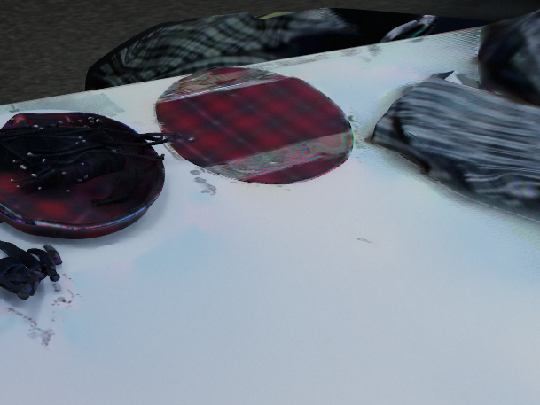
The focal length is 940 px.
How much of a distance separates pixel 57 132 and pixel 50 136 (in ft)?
0.068

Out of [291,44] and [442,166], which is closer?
[442,166]

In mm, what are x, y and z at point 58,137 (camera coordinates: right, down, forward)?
(-291, -89, 1287)

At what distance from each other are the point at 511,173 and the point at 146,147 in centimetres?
53.5

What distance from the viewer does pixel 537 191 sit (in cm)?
137.6

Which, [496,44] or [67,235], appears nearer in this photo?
[67,235]

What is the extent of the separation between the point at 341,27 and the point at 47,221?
3.030ft

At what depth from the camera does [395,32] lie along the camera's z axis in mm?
1920

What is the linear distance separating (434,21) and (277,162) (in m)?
0.766

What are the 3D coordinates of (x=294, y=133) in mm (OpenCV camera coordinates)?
(39, -108, 1466)

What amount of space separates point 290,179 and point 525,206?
0.351 meters

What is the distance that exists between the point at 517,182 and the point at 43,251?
27.02 inches

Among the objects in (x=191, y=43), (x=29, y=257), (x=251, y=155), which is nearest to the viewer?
(x=29, y=257)

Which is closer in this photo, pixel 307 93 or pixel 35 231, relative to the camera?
pixel 35 231

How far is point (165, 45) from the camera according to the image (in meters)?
1.948

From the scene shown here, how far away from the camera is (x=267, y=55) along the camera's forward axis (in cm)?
184.1

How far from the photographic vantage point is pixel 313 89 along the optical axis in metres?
1.576

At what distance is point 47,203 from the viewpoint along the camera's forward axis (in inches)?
48.64

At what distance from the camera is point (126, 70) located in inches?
78.49

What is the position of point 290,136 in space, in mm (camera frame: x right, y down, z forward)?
(32, -103, 1459)

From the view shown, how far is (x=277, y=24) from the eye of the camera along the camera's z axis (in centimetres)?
184.6

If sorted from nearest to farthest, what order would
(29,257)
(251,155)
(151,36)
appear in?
(29,257), (251,155), (151,36)

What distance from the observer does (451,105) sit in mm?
1545
